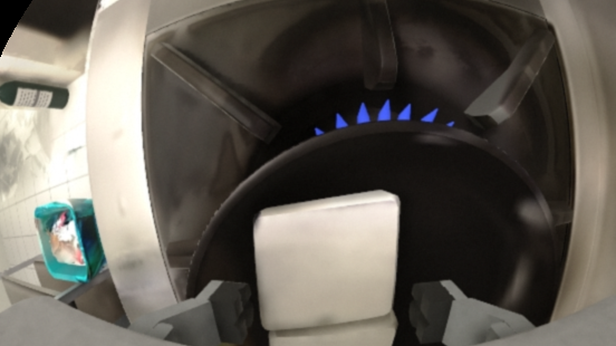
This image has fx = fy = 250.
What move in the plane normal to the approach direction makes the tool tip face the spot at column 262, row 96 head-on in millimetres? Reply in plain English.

About 41 mm left and 92 mm up.

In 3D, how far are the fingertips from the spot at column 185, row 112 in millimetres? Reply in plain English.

I'd put it at 132 mm.

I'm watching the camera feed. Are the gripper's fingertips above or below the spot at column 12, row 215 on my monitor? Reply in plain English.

In the photo, the gripper's fingertips are below the spot at column 12, row 215.

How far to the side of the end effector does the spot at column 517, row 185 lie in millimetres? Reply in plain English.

My estimate is 82 mm right.

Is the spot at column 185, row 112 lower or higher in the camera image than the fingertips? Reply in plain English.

The spot at column 185, row 112 is higher in the camera image.

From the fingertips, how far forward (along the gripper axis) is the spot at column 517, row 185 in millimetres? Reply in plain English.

Approx. 7 mm.

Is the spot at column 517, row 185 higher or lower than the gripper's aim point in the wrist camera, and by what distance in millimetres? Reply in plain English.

Target offset 44 mm up.

